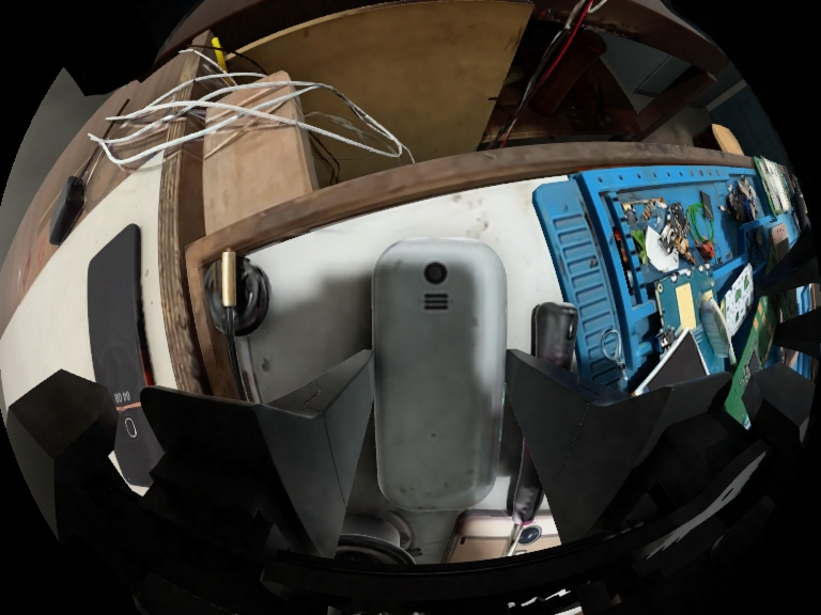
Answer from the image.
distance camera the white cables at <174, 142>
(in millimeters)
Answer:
Approx. 109 mm.
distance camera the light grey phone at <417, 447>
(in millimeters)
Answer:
Approx. 103 mm.
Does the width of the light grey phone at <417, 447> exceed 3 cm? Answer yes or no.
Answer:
Yes.
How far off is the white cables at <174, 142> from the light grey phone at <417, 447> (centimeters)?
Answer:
Approx. 20.2 cm.
